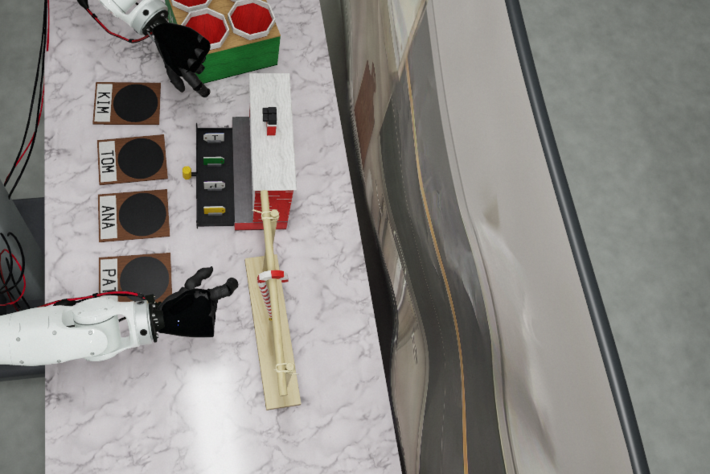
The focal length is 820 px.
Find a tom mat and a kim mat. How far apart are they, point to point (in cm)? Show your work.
Tom mat: at (122, 162), depth: about 190.3 cm
Kim mat: at (121, 100), depth: about 197.4 cm
Gap across the image: about 15.3 cm
Depth gap = 197.4 - 190.3 = 7.1 cm
Straight-line distance = sqrt(gap across the image^2 + depth gap^2) = sqrt(15.3^2 + 7.1^2) = 16.9 cm
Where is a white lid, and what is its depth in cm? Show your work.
Location: (265, 121)
Edges: (251, 132), (293, 131)
Apparent span = sqrt((293 - 251)^2 + (132 - 131)^2) = 42 px
Actual span: about 8.9 cm
Depth = focal length * actual span / apparent span = 820 * 8.9 / 42 = 173.8 cm
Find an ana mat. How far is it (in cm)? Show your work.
Location: (152, 216)
Edges: (98, 218), (168, 213)
Apparent span = sqrt((168 - 98)^2 + (218 - 213)^2) = 70 px
Actual span: about 15.7 cm
Depth = focal length * actual span / apparent span = 820 * 15.7 / 70 = 183.9 cm
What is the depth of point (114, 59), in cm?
202.7
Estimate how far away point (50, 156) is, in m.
1.90
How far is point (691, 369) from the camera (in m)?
2.58
